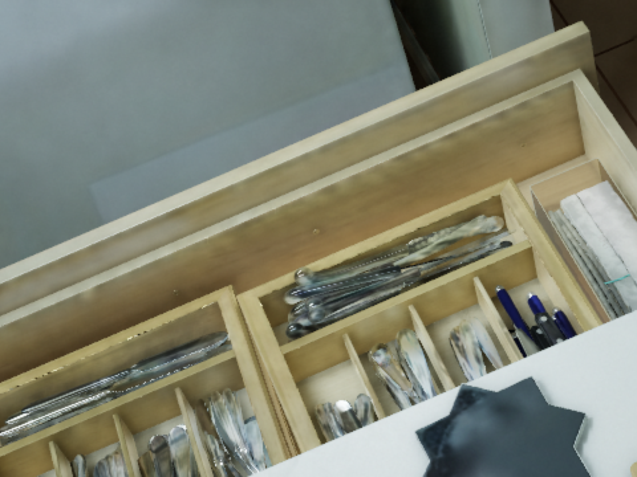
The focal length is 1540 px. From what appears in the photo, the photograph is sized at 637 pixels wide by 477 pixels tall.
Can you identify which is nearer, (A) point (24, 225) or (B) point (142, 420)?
(B) point (142, 420)

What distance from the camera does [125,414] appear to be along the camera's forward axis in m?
1.51

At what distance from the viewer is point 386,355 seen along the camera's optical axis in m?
1.48

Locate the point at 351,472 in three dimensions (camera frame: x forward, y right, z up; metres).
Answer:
(1.215, 0.026, -0.185)

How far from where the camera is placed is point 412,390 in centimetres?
143.7

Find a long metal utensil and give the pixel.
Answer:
(24, 424)

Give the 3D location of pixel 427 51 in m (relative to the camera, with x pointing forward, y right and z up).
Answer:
(2.765, 0.196, 0.337)

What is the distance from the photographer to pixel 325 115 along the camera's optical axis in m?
2.34

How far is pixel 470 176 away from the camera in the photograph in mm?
1597

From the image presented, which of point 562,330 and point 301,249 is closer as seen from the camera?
point 562,330

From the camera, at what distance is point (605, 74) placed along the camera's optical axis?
8.714 feet

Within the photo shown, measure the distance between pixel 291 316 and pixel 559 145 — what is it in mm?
336

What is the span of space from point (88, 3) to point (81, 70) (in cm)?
11.2

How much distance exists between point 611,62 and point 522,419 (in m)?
1.58

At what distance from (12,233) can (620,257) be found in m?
1.10

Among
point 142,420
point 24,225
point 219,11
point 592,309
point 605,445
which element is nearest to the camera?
point 605,445

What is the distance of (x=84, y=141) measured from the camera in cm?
221.3

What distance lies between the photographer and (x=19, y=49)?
206.7 cm
